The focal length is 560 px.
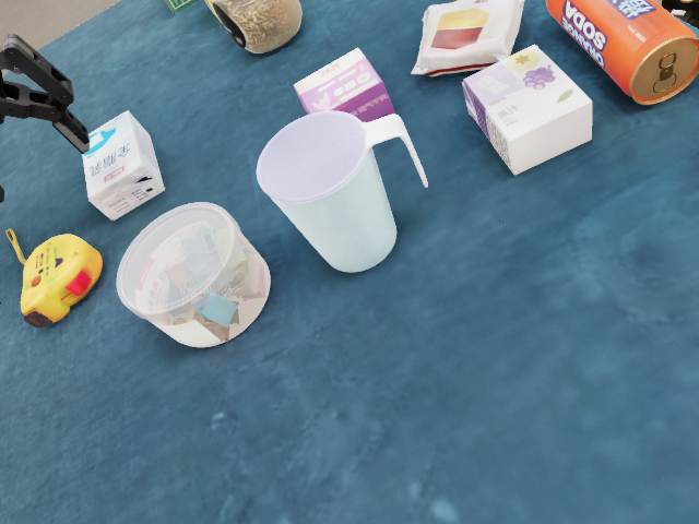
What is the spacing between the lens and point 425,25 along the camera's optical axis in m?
0.545

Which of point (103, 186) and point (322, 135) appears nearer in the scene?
point (322, 135)

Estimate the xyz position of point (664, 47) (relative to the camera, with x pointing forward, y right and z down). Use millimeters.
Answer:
(389, 220, -150)

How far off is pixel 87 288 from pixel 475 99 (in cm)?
38.9

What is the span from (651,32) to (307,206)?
273 mm

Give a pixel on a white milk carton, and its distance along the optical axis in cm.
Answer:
(118, 163), 56.6 cm

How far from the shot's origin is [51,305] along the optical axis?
1.672 ft

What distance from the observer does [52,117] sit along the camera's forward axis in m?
0.462

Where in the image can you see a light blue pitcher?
(345, 215)

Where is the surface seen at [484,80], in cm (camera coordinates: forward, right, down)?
(44.9, 10.9, -14.6)

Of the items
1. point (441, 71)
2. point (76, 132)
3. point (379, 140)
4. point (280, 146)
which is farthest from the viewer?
point (441, 71)

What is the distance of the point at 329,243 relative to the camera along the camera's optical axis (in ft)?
1.314

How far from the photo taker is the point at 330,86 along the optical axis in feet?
1.665

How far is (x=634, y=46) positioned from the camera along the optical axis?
0.399 metres

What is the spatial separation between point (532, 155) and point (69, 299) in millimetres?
427

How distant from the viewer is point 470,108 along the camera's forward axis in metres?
0.473

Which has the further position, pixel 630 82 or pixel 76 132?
pixel 76 132

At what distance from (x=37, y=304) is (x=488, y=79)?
43.6 centimetres

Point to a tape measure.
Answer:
(56, 260)

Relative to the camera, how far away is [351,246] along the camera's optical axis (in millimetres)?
403
